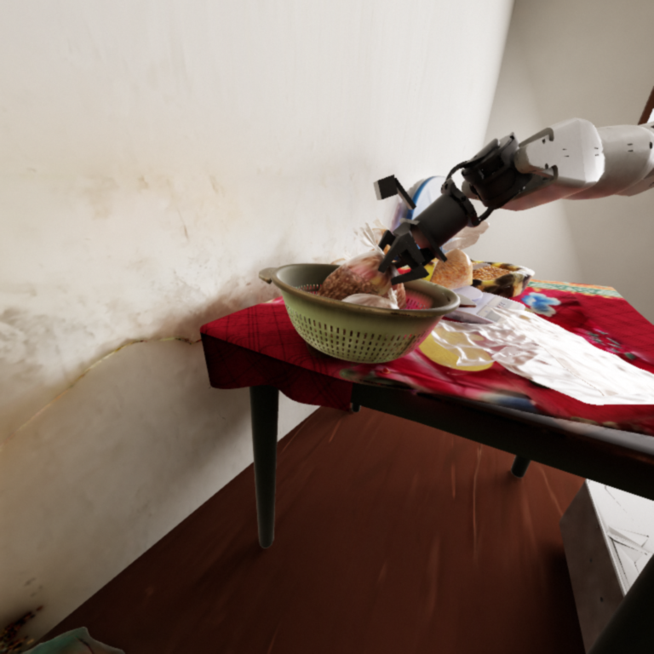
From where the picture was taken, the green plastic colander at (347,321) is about 287 mm away.
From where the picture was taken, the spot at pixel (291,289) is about 296 mm away.
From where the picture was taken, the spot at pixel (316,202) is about 908 mm away.
